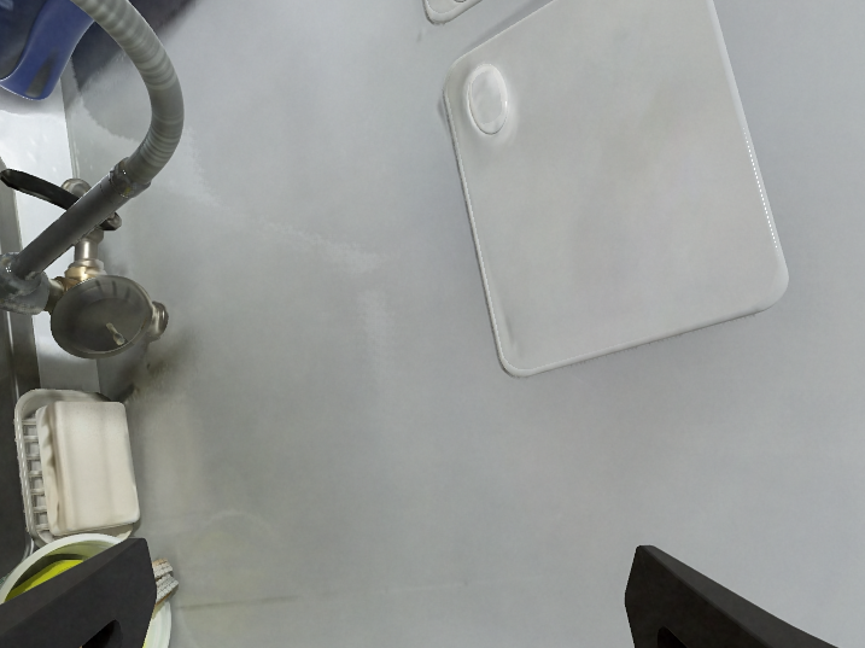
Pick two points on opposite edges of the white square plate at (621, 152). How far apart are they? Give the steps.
Real size ≈ 13.3 cm
Edge pixels: (465, 196), (745, 118)
Size in the image = √((745 − 465)² + (196 − 118)²) = 291 px
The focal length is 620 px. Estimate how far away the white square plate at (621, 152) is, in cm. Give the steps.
Depth = focal length × real size ÷ size in the image = 620 × 13.3 ÷ 291 = 28.3 cm
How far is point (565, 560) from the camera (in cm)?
30.8
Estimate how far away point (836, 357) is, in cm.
24.8
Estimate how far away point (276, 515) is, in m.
0.415
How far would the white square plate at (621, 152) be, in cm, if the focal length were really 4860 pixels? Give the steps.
Depth = focal length × real size ÷ size in the image = 4860 × 13.3 ÷ 291 = 222.1 cm
